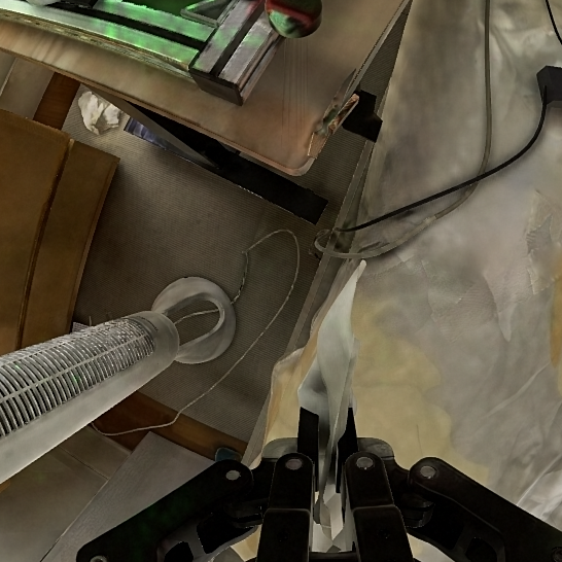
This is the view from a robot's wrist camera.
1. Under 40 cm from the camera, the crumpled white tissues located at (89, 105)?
No
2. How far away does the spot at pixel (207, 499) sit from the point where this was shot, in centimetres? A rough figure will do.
9 cm
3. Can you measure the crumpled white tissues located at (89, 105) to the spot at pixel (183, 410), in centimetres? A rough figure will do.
104 cm
